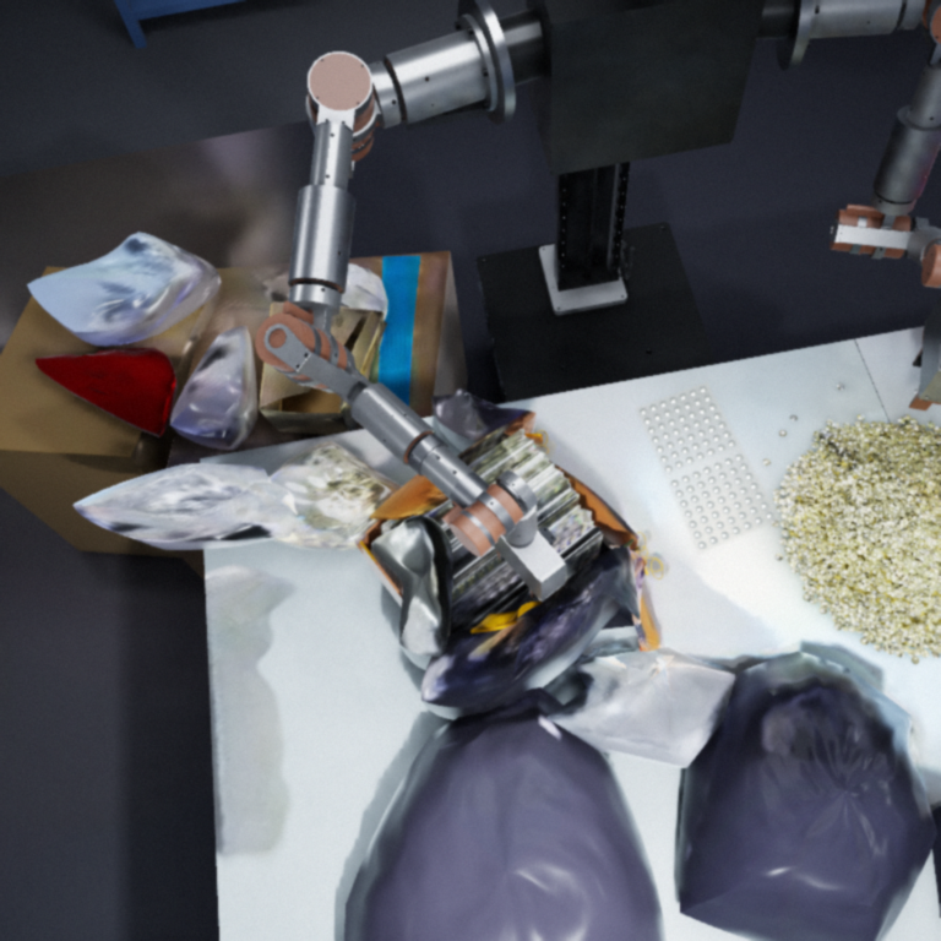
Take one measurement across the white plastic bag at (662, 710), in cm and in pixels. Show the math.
Physical size ≈ 20.2 cm
Opposite edges: (581, 676), (714, 732)
Apparent size = √((714 − 581)² + (732 − 676)²) = 144 px
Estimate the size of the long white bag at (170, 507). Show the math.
Physical size ≈ 32.4 cm
Opposite edges: (79, 513), (293, 500)
Apparent size = √((293 − 79)² + (513 − 500)²) = 214 px
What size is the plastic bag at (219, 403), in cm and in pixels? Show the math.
Physical size ≈ 23.6 cm
Opposite edges: (199, 444), (251, 342)
Apparent size = √((251 − 199)² + (444 − 342)²) = 114 px
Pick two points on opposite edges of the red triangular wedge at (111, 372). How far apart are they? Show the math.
Physical size ≈ 13.0 cm
Opposite edges: (94, 405), (124, 349)
Apparent size = √((124 − 94)² + (405 − 349)²) = 64 px
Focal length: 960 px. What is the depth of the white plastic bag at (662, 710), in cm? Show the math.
Depth = focal length × physical size ÷ apparent size = 960 × 20.2 ÷ 144 = 134.7 cm
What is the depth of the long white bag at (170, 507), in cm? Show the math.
Depth = focal length × physical size ÷ apparent size = 960 × 32.4 ÷ 214 = 145.3 cm
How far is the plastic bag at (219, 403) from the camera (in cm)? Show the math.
Depth = focal length × physical size ÷ apparent size = 960 × 23.6 ÷ 114 = 198.7 cm
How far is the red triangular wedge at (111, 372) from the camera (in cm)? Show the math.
Depth = focal length × physical size ÷ apparent size = 960 × 13.0 ÷ 64 = 195.0 cm
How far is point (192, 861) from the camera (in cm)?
210.9
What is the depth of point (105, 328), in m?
1.931
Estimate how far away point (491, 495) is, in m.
1.141
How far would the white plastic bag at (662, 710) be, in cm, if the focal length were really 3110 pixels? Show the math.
Depth = focal length × physical size ÷ apparent size = 3110 × 20.2 ÷ 144 = 436.3 cm
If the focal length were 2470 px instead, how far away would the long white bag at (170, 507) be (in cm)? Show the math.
Depth = focal length × physical size ÷ apparent size = 2470 × 32.4 ÷ 214 = 374.0 cm
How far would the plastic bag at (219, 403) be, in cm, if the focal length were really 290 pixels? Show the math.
Depth = focal length × physical size ÷ apparent size = 290 × 23.6 ÷ 114 = 60.0 cm
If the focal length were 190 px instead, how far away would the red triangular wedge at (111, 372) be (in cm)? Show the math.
Depth = focal length × physical size ÷ apparent size = 190 × 13.0 ÷ 64 = 38.6 cm
